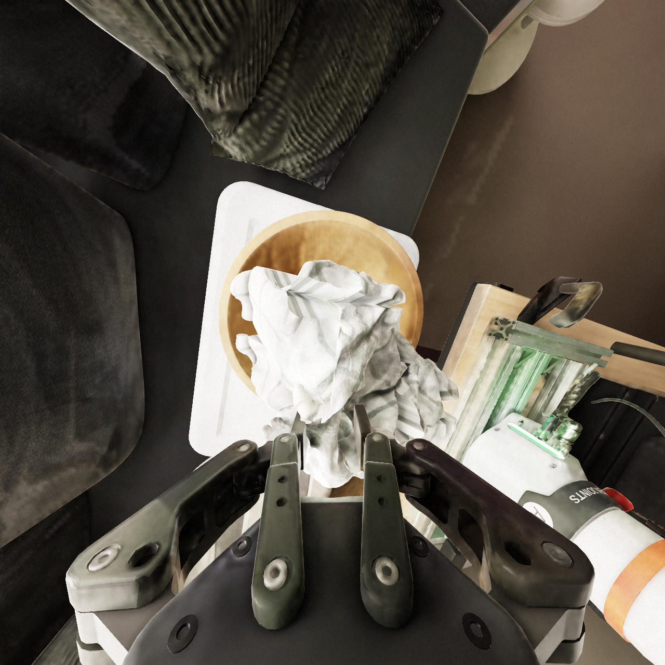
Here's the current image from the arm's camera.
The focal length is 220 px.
Q1. Pixel (225, 500) or pixel (95, 432): which one is farther away from the camera? Answer in a sentence.
A1. Pixel (95, 432) is deeper.

Q2. Is pixel (220, 413) in front of pixel (461, 360), as seen from the camera? (yes/no)
A2. no

Q3. What is the true 3D distance from pixel (349, 14) to pixel (642, 566)? Tell me briefly.
A3. About 80.8 cm.

Q4. Next, the distance between pixel (220, 413) and pixel (255, 544). Answer in a sentence.
A4. My estimate is 47.6 cm.

Q5. From where this photo was taken, how far away is pixel (349, 14)? Tell me briefly.
A5. Around 34.4 cm.

Q6. How far back from the lens is pixel (642, 566)? Tell me briefly.
A6. Looks like 22.1 cm.

